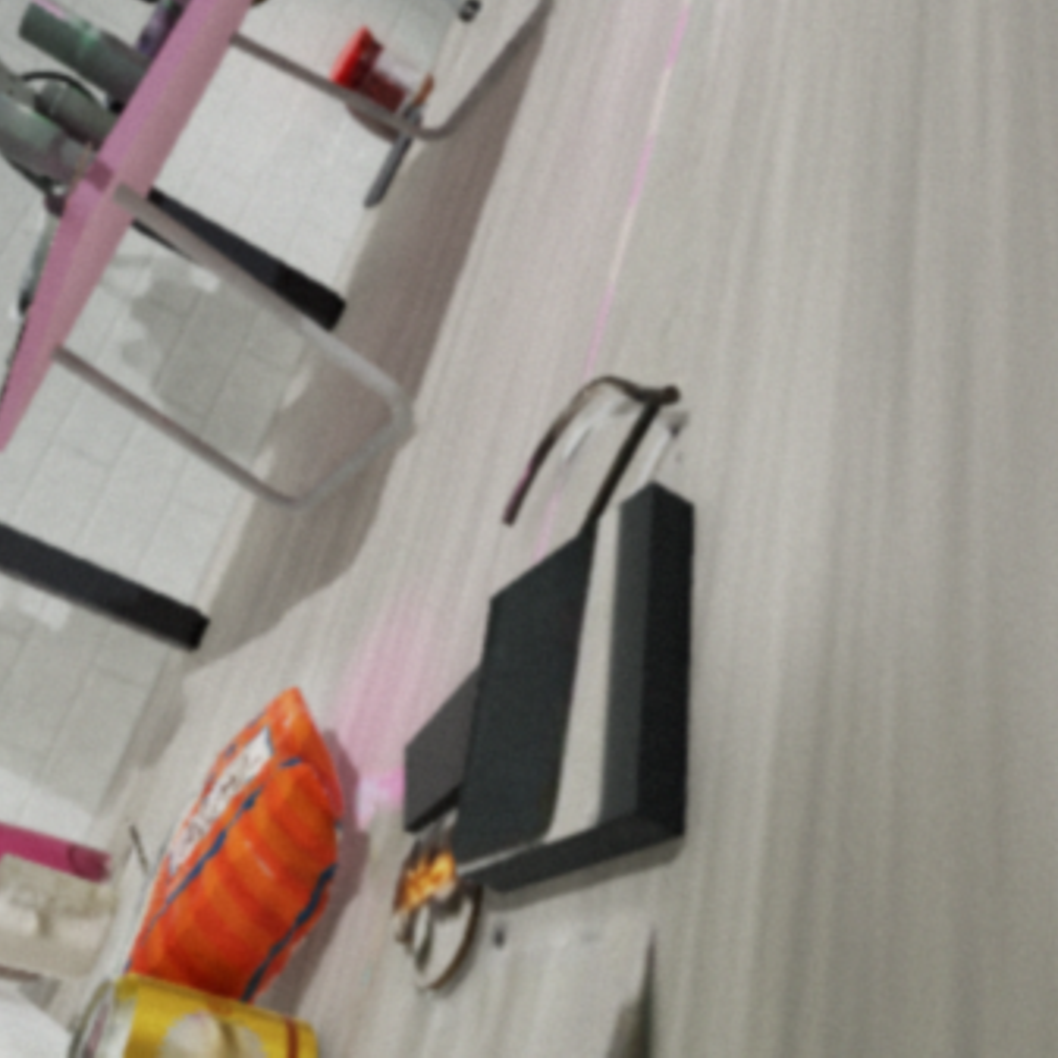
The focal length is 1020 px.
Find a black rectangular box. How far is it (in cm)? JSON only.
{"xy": [601, 648], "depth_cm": 37.8}
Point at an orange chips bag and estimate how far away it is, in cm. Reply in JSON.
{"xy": [265, 896], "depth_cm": 50.0}
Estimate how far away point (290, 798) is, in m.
0.503
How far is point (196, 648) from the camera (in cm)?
116.0
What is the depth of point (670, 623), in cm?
36.8
